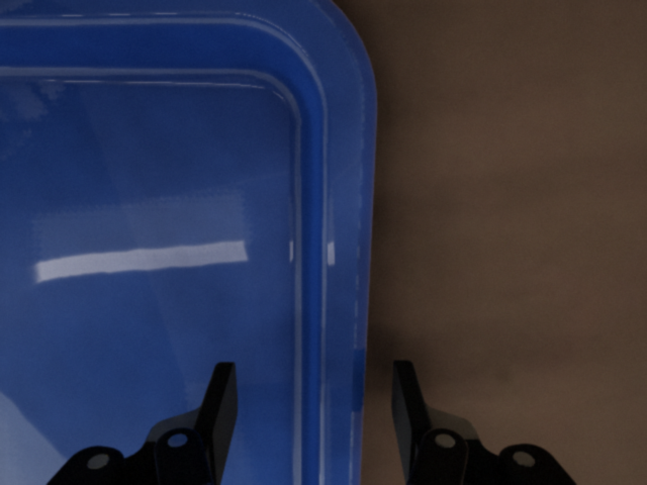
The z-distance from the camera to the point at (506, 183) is 16 cm.
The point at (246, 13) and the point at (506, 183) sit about 9 cm from each other.
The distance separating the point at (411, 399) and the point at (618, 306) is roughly 7 cm.
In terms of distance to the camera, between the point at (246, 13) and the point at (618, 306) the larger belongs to the point at (618, 306).
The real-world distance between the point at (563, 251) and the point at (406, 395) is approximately 7 cm.
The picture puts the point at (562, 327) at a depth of 17 cm.
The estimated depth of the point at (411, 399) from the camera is 15 cm.
